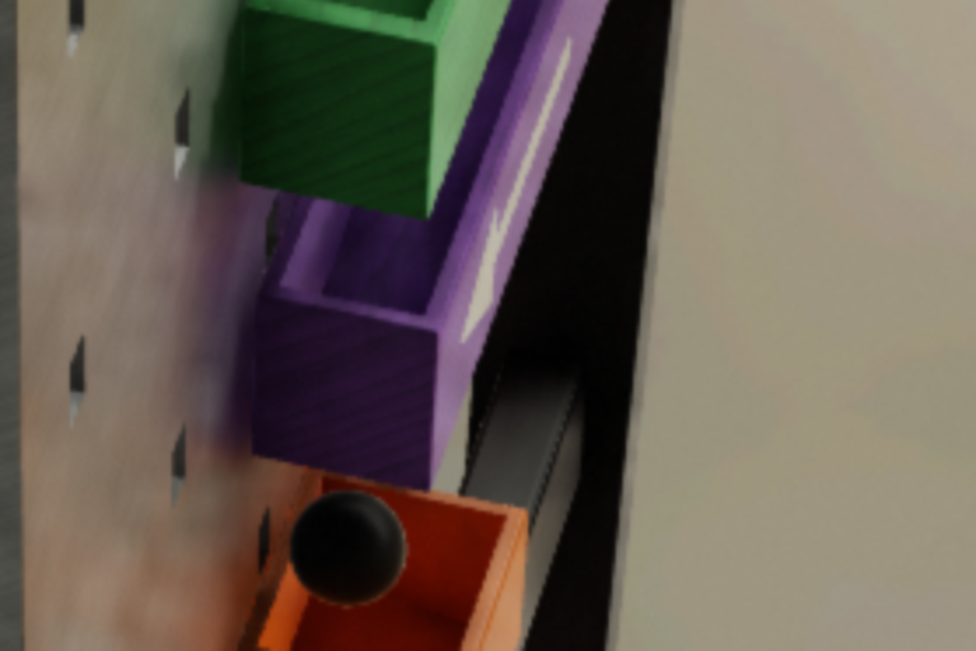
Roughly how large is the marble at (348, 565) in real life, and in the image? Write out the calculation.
True size ≈ 1.8 cm
Edge pixels: (348, 490), (348, 608)
Apparent size = 608 − 490 = 118 px
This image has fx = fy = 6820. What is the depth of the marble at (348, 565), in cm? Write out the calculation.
Depth = focal length × true size ÷ apparent size = 6820 × 1.8 ÷ 118 = 104.0 cm
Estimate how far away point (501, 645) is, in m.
1.068
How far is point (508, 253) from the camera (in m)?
1.050
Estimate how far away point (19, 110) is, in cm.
83.1
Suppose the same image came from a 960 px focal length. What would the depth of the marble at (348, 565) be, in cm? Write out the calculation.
Depth = focal length × true size ÷ apparent size = 960 × 1.8 ÷ 118 = 14.6 cm
